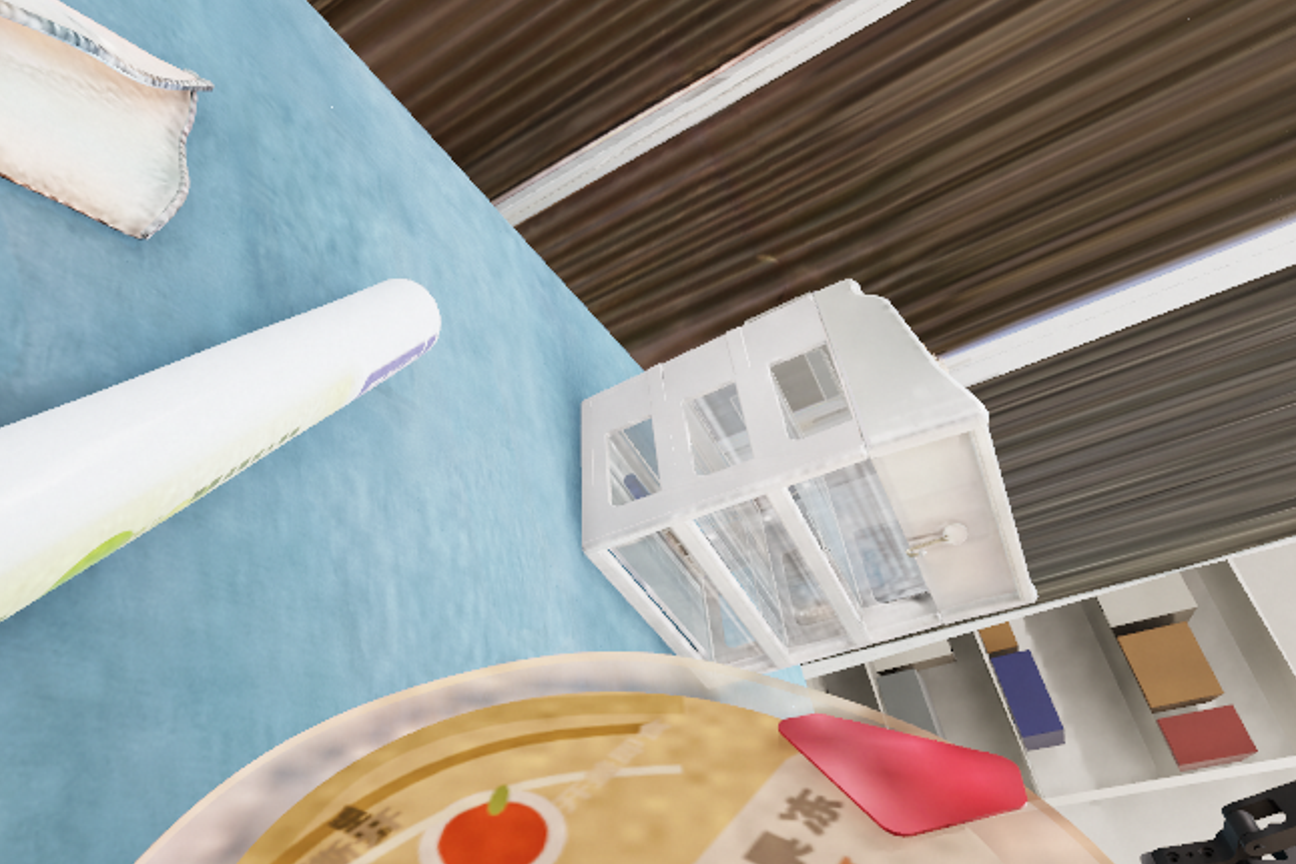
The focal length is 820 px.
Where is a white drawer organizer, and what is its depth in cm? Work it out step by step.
Location: (887, 446)
Edge pixels: (581, 537), (988, 427)
Apparent size = √((988 - 581)² + (537 - 427)²) = 422 px
Physical size ≈ 24.6 cm
Depth = focal length × physical size / apparent size = 820 × 24.6 / 422 = 47.8 cm
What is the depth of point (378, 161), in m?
0.472
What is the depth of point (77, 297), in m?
0.251
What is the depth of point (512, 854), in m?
0.078
